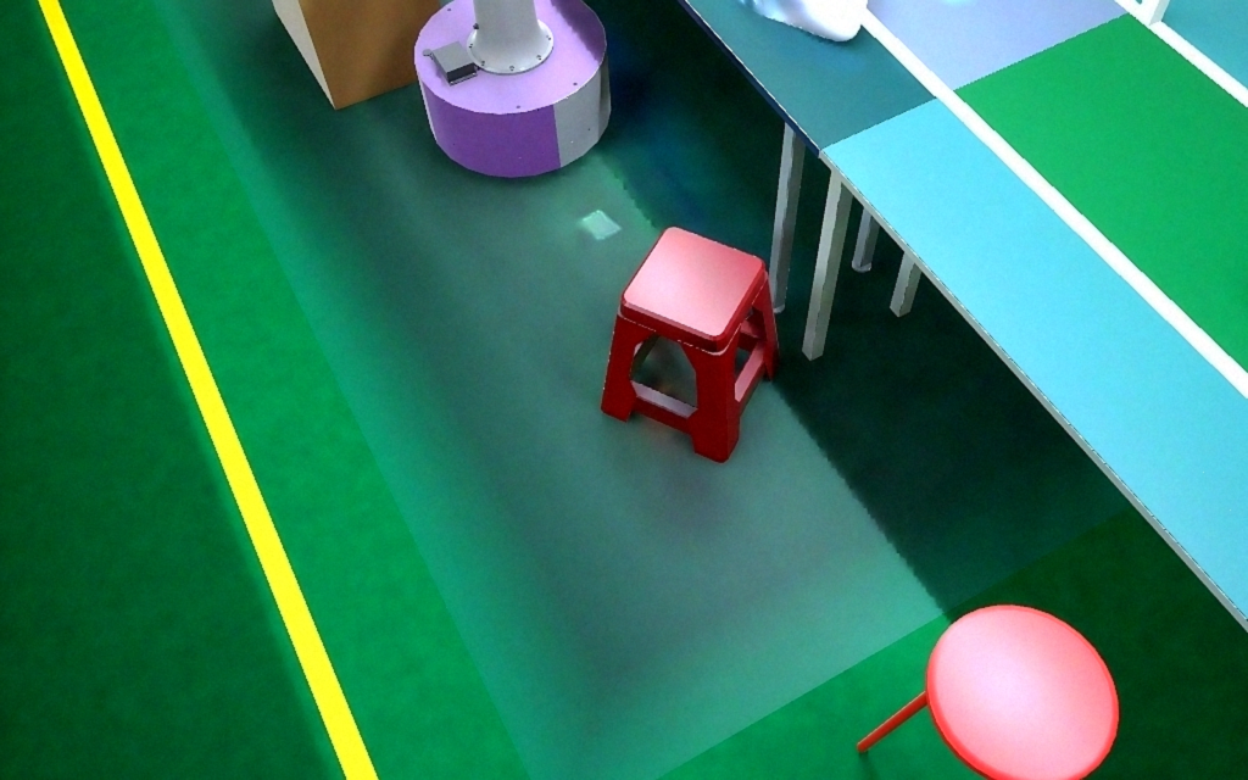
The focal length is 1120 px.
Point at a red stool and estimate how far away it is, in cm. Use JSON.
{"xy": [696, 291], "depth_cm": 255.5}
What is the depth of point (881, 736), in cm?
229.1
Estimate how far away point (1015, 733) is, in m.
1.876
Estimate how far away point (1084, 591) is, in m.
2.592
